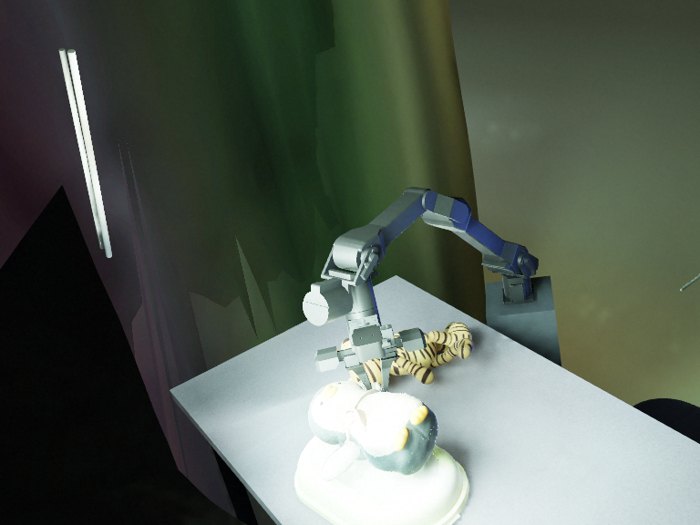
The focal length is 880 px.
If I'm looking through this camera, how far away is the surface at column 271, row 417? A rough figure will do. Approximately 168 centimeters.
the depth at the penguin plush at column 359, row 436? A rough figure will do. Approximately 136 centimeters.
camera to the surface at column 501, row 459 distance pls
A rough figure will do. Approximately 145 centimeters.
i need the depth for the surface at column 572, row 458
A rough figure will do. Approximately 143 centimeters.
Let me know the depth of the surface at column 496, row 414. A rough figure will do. Approximately 156 centimeters.
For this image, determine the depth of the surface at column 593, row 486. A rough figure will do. Approximately 136 centimeters.
